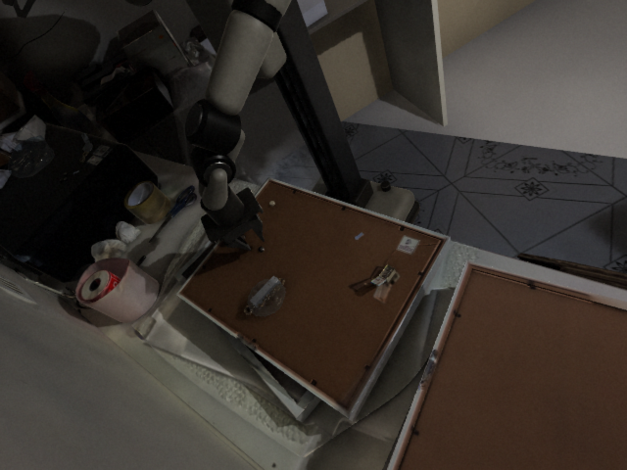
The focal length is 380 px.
**ok so the black open-topped bin at <120, 123> and the pale pink cylinder at <115, 279>, which one is further away from the camera in this shot**
the black open-topped bin

**what depth is the spot at pixel <328, 48> at**
around 1926 mm

**How far does the black open-topped bin at <120, 123> sit from the pale pink cylinder at <115, 279>?**
around 715 mm

**2000 mm — is the spot at pixel <565, 219> closer than that to the camera?**
yes

**Please give distance of the spot at pixel <329, 354> from the spot at pixel <150, 386>.**
around 314 mm

**Is the spot at pixel <150, 386> more than 1400 mm from where the picture was taken?**
no

